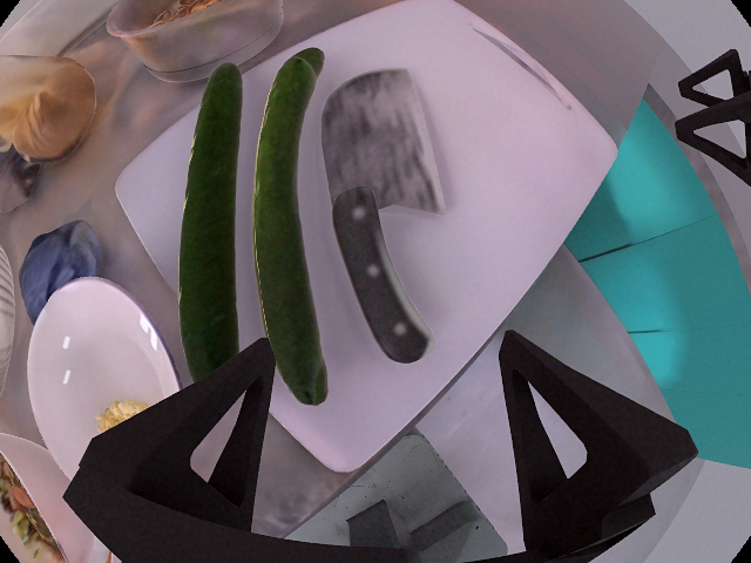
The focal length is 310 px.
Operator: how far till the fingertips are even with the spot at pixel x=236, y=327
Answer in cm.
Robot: 5.5 centimeters
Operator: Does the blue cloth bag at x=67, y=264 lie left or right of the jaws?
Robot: left
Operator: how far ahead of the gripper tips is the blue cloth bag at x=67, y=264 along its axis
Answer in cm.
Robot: 5.6 centimeters
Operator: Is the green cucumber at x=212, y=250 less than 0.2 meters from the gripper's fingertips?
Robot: yes
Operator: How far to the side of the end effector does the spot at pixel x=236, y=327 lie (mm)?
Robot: left 95 millimeters
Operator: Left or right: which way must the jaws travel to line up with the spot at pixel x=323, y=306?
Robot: left
